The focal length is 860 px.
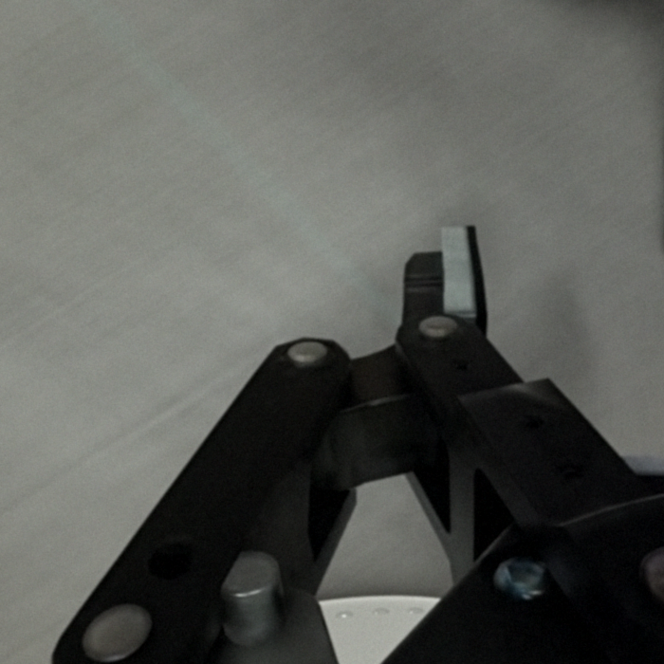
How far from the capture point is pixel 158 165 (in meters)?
0.17

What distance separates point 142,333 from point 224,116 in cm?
5.1

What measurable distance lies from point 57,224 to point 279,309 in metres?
0.05

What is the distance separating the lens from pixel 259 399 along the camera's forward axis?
11.1cm

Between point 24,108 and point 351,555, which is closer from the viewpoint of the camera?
point 24,108

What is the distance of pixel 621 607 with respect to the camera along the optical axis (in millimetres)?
69

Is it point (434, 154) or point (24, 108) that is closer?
point (24, 108)

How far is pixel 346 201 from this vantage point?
0.614ft

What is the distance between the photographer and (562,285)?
0.21m

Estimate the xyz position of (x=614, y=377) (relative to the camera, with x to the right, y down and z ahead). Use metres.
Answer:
(0.076, 0.012, 0.226)

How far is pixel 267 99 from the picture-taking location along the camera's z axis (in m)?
0.17

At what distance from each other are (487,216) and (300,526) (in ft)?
0.36

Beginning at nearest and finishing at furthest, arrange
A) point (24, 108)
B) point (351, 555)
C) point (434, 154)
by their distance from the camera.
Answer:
point (24, 108), point (434, 154), point (351, 555)

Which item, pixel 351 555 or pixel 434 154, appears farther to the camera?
pixel 351 555

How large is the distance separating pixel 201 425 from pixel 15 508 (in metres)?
0.04

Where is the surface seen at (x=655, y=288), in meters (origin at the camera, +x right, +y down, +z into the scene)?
(0.084, -0.011, 0.216)

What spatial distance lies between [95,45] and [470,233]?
0.08 metres

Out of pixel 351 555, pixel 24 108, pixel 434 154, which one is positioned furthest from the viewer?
pixel 351 555

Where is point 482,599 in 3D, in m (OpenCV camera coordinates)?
(0.014, 0.025, 0.082)

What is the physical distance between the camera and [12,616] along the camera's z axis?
0.725 feet

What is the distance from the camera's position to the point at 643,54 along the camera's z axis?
184 mm

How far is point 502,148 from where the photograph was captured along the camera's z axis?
18.8cm

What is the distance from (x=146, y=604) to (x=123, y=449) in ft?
0.41
